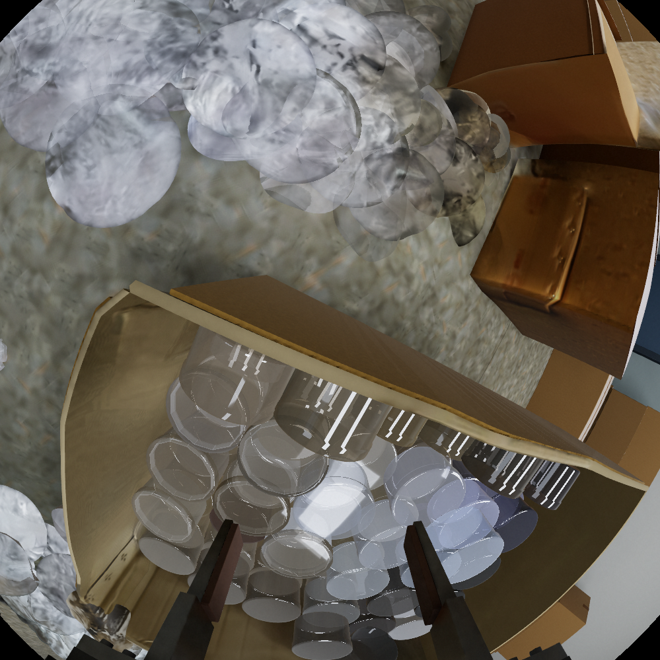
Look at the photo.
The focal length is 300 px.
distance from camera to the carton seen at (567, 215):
45.0cm
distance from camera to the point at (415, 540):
10.0cm
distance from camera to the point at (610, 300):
35.6cm
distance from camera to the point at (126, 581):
25.8cm
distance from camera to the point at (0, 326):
23.1cm
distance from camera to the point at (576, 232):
43.1cm
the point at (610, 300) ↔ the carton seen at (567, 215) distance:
20.8cm
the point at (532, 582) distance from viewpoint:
28.9cm
